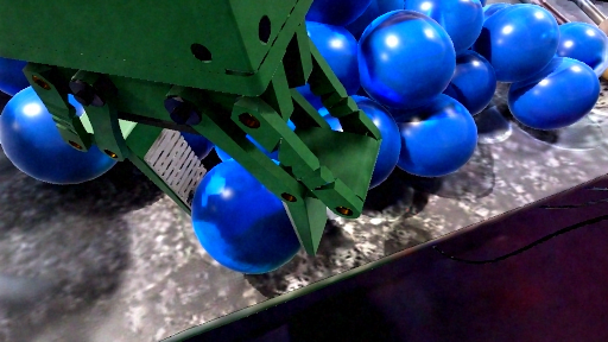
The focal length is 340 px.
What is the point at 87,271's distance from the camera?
200 mm

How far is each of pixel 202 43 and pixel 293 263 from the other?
0.571ft

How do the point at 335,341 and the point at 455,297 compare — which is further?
the point at 455,297

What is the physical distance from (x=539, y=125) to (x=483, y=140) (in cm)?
4.9

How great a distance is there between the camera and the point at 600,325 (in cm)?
98.0

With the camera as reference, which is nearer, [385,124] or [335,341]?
[385,124]

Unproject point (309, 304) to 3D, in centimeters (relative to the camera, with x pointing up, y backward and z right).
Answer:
(-36.0, -92.3, 1.4)

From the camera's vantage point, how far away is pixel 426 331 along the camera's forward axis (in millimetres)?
916

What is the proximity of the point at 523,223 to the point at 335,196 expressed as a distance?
129.5 centimetres

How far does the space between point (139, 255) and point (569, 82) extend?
1.128 feet

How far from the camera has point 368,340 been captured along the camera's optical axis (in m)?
0.887

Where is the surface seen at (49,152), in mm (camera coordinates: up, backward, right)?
(10, -190, -142)

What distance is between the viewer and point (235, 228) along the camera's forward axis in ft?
0.523

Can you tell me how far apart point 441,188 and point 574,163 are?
0.135 metres

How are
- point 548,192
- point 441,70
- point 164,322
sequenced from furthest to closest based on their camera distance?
point 548,192 > point 441,70 > point 164,322

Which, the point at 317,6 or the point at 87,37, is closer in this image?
the point at 87,37

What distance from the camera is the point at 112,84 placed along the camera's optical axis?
11.3cm

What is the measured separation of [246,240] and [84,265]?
0.112 metres

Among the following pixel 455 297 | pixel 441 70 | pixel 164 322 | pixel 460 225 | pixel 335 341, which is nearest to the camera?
pixel 164 322

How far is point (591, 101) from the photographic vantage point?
0.918ft

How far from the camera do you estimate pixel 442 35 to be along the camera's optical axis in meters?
0.213

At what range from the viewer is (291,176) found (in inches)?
4.62

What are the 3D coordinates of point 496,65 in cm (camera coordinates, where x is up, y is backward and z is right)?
(8.7, -28.3, 15.9)
